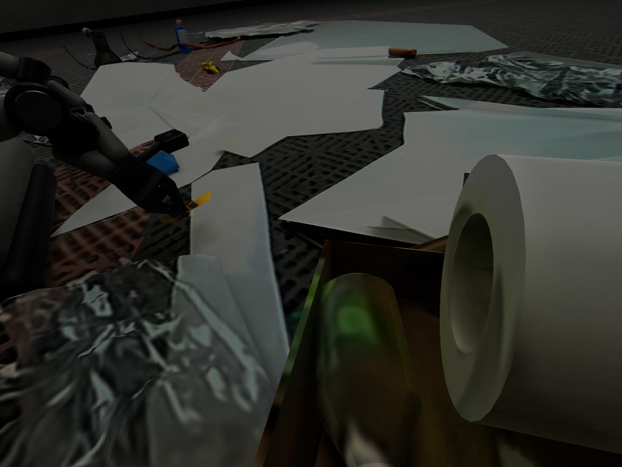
Question: how far behind point (585, 77), depth-wise, is the pale sheet at (464, 45) (cm)? Round it. Digits only.
Answer: 71

Question: What is the distance between the camera and the greenish bottle at (365, 385) (cm)? Round it. Digits only.
Answer: 19

Question: I'd like to know the distance between the greenish bottle at (365, 385) and the crumpled silver film at (581, 76). I need it in cm. Round it. Digits only.
Answer: 150

Question: Is it more than 90 centimeters from the camera to the crumpled silver film at (581, 76)? Return a boolean.
Answer: true

Question: Is point (607, 210) more distant from the camera than 20 centimeters? Return a boolean.
Answer: false

Question: Which is nearer in depth, point (482, 449) or point (239, 430)?
Answer: point (482, 449)

Question: Which of point (299, 437) and point (6, 433) is at the greater distance from the camera?
Answer: point (6, 433)

